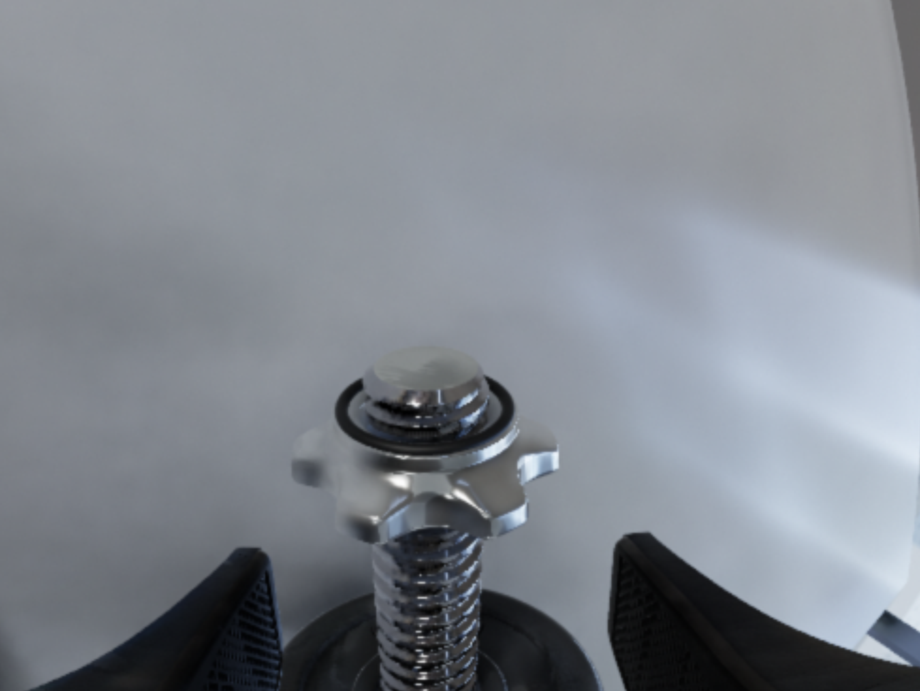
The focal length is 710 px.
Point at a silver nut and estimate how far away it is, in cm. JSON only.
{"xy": [367, 496], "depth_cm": 12.1}
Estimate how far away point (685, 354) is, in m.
0.242
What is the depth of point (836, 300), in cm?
28.4
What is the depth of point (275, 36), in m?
0.150
